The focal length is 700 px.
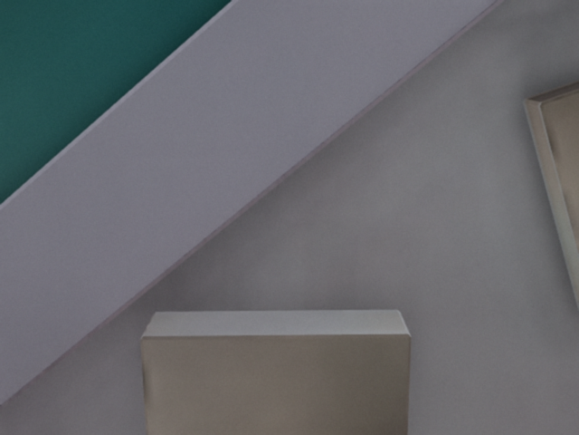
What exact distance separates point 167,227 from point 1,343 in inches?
1.06

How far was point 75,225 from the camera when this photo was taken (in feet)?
0.280

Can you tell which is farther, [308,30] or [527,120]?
[527,120]

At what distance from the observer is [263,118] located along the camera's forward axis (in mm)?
82

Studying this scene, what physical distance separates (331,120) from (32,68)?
0.138 feet

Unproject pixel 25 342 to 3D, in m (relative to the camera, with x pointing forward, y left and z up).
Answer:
(0.089, 0.034, -0.016)

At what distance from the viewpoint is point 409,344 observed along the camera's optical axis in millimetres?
96

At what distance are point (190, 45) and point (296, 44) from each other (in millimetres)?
12

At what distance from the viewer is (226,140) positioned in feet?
0.271

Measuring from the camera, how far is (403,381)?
98mm

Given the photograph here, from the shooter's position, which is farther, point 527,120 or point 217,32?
point 527,120

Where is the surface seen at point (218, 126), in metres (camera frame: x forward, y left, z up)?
(0.082, 0.008, 0.011)

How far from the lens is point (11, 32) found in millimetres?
92

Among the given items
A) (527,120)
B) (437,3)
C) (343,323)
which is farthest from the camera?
(527,120)

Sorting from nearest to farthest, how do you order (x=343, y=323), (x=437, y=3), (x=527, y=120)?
(x=437, y=3) < (x=343, y=323) < (x=527, y=120)

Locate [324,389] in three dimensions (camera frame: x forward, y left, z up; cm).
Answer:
(9.8, -0.5, -2.4)

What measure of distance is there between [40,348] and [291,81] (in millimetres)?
47

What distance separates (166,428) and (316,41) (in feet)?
0.188

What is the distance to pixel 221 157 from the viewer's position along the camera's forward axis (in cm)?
8.3

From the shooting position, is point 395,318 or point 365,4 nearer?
point 365,4

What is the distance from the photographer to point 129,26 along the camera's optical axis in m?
0.092

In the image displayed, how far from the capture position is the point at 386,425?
0.099 m
